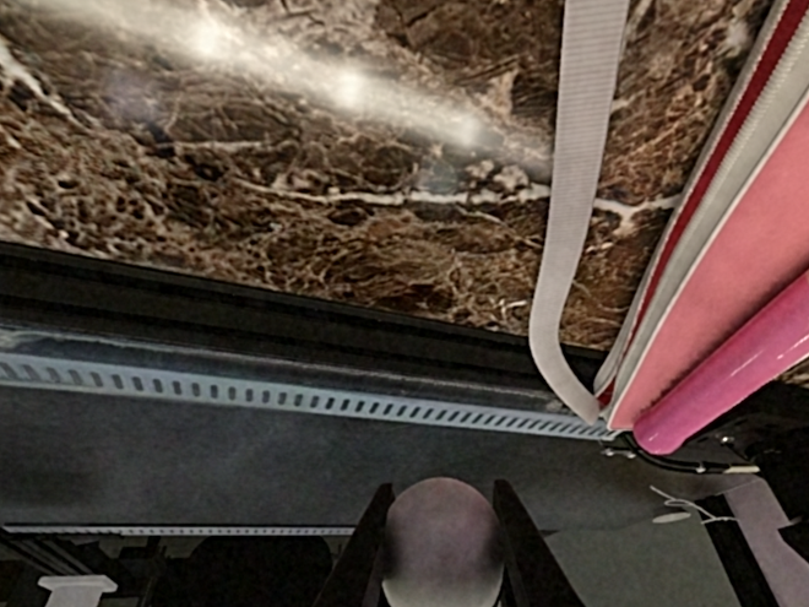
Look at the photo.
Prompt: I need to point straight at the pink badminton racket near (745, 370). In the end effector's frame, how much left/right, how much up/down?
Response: It's 151 millimetres right and 36 millimetres down.

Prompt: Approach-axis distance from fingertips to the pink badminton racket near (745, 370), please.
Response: Approx. 96 millimetres.

